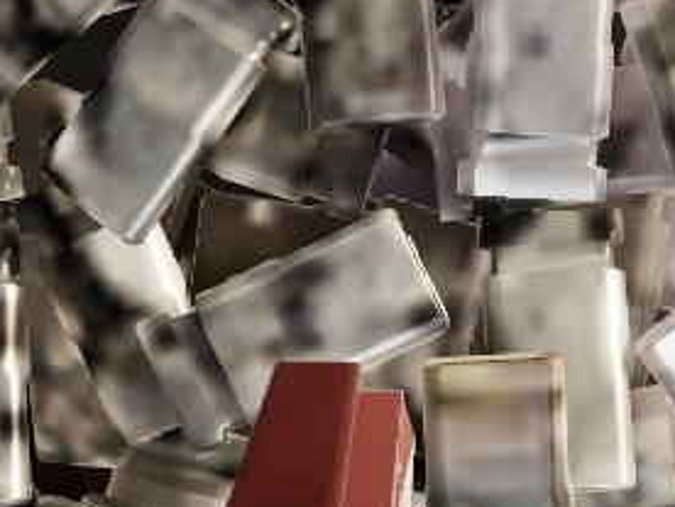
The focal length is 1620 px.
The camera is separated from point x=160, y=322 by 9.8cm.
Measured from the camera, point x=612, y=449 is 9.6cm away.
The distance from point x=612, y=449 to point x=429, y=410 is 1.2cm.
